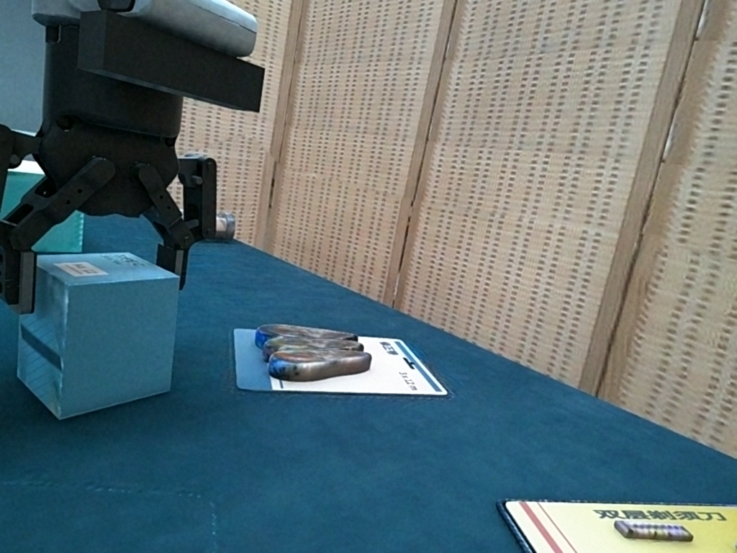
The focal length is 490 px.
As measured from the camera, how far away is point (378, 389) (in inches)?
15.82

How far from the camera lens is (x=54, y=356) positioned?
291 millimetres

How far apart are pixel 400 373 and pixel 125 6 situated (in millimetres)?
332

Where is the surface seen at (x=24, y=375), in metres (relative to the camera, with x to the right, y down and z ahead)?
(-0.224, 0.064, 0.322)

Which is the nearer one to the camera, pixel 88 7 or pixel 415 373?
pixel 88 7

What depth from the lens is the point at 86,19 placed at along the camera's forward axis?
0.225 m

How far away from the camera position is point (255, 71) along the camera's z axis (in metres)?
0.282

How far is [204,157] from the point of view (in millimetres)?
349

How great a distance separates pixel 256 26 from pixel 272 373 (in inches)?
9.65

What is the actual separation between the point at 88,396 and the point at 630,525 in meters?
0.323

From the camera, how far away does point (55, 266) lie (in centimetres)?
30.3

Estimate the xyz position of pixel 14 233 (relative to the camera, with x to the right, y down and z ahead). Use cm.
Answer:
(-19.1, -2.3, 26.6)

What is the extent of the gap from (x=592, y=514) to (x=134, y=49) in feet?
1.125

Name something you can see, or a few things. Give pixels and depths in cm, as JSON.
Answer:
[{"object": "small light blue box", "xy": [122, 312], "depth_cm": 30.4}]

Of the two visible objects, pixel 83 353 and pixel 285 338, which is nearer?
pixel 83 353

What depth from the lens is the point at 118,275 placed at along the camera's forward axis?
30.8cm

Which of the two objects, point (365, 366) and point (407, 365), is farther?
point (407, 365)

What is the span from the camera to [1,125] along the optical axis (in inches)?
9.82
